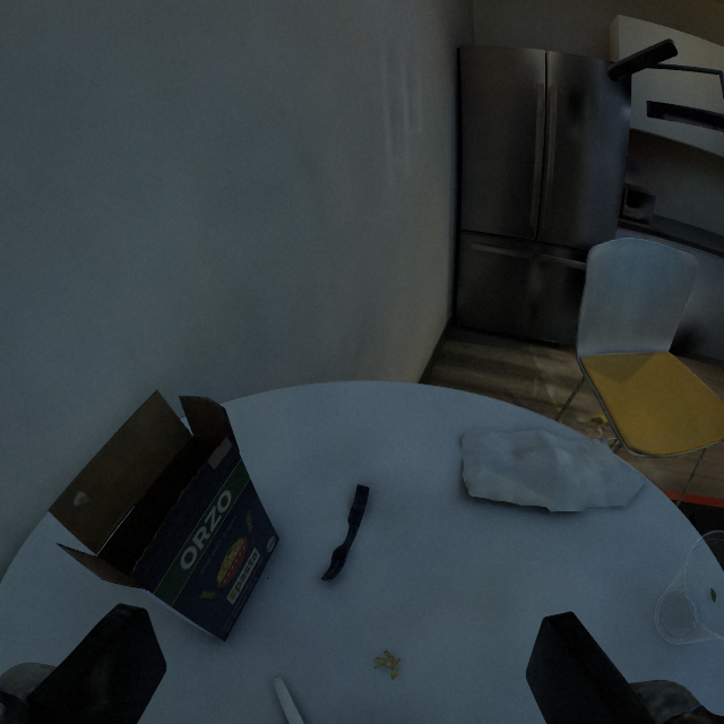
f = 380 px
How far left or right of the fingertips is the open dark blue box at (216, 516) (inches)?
Just about 3.4 in to the left.
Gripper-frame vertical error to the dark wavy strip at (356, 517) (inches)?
It's 3.4 in down.
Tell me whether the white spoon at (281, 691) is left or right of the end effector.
Easy: left.
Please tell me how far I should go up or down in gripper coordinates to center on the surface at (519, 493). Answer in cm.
The up/down move of the end effector in its own frame that lines it up with the surface at (519, 493) is 6.6 cm down.
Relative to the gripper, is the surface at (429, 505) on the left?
No.
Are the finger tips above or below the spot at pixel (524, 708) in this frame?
The finger tips appear above the spot at pixel (524, 708) in the frame.
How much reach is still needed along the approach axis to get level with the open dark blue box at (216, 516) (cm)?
Close to 13.7 cm.
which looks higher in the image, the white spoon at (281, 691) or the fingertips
The fingertips are higher in the image.
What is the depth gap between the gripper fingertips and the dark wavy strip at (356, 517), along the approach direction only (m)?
0.244 m ahead.
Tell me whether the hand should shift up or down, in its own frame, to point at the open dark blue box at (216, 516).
Shift down.
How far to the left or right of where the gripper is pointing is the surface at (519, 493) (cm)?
Roughly 15.0 cm to the right.
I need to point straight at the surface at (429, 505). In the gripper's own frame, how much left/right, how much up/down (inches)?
Move 2.6 in to the right and 3.1 in down.
